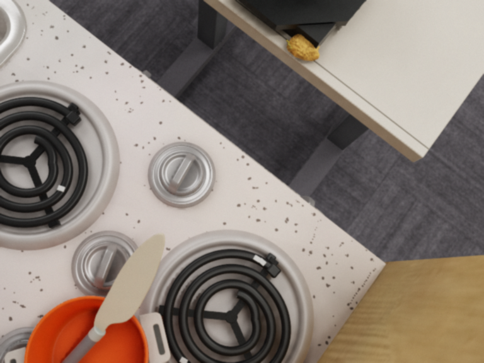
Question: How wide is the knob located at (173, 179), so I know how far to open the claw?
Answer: 56 mm

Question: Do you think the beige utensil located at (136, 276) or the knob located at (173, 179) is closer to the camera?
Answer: the beige utensil

